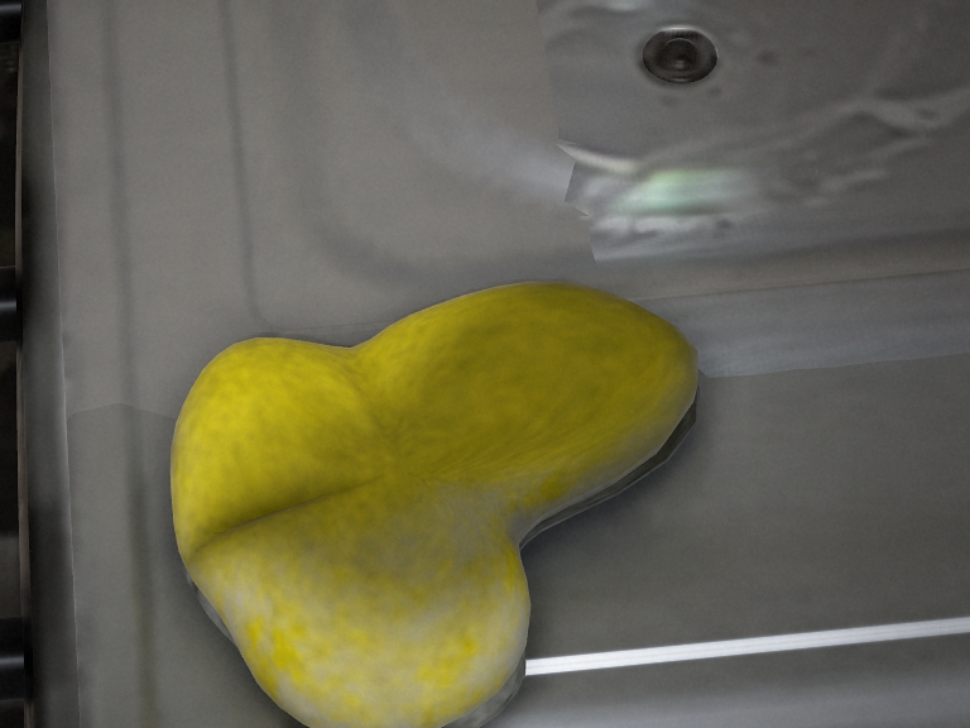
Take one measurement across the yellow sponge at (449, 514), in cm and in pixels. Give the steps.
Actual size ≈ 8.7 cm
Opposite edges: (183, 571), (651, 472)
Size in the image = √((651 - 183)² + (571 - 472)²) = 478 px
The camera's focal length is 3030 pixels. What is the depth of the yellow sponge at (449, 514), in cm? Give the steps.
Distance from the camera = focal length · actual size / size in the image = 3030 · 8.7 / 478 = 55.1 cm
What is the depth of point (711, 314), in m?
0.564
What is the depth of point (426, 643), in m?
0.503
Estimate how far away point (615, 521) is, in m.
0.540
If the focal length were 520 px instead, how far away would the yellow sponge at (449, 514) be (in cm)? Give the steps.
Distance from the camera = focal length · actual size / size in the image = 520 · 8.7 / 478 = 9.5 cm
